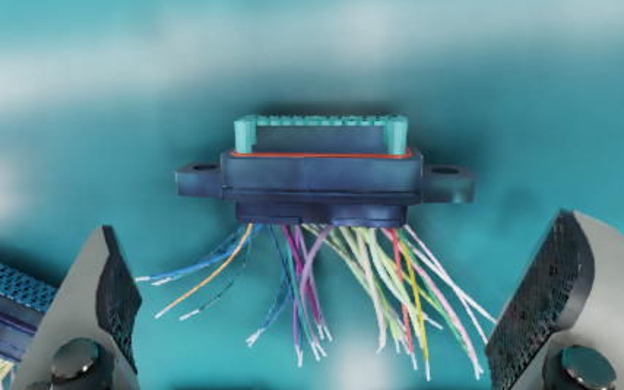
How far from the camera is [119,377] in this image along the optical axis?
3.31 inches

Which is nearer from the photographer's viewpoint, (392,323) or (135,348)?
(392,323)

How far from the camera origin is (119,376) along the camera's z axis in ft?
0.28

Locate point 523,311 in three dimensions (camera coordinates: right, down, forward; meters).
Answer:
(0.053, 0.029, 0.106)

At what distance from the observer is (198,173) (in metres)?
0.13

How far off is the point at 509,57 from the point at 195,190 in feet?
0.34

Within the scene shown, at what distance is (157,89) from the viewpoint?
14.3 centimetres

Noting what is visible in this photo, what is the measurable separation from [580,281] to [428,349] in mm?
120

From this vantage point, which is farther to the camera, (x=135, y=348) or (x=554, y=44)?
(x=135, y=348)

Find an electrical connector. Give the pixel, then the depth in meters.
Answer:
(2,322), 0.171 meters

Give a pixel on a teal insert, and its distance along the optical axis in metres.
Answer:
[398, 145], 0.121 metres

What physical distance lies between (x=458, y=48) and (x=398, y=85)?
20mm

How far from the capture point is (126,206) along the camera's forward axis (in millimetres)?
167

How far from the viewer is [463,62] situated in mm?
129

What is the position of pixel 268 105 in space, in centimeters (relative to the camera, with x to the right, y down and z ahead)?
(-1.5, -3.0, 14.2)

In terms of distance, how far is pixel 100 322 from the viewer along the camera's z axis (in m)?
0.09

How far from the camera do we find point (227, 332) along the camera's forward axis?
0.20m

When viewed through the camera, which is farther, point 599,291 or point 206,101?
point 206,101

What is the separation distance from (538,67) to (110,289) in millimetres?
134
